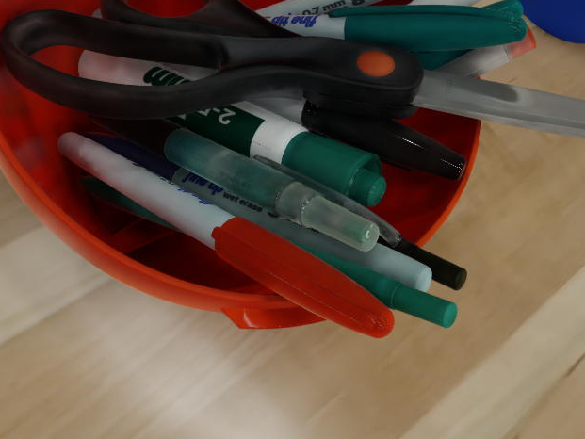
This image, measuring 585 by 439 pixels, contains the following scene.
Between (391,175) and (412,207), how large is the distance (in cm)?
2.6

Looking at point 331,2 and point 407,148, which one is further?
point 331,2

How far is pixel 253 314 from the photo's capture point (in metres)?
0.165

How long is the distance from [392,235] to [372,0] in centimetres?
8.6

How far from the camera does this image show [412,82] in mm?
179

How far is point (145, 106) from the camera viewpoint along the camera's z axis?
0.176 m

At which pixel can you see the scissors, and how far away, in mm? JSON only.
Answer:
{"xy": [303, 70], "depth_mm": 180}

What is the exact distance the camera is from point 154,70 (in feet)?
0.711

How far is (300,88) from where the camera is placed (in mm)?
184

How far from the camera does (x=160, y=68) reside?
218mm

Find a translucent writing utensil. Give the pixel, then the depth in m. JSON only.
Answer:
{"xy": [325, 205], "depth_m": 0.163}

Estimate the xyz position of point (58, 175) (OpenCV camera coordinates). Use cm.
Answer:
(-7.6, -1.5, 22.7)

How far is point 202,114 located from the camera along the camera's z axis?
20.3 centimetres

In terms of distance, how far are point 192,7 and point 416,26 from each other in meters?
0.102

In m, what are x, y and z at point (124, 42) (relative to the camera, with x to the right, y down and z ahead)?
(-0.046, -0.049, 0.189)

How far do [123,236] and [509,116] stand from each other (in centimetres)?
12.8

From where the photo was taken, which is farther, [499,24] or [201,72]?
[201,72]

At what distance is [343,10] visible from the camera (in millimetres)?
193

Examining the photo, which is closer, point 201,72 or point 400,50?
point 400,50
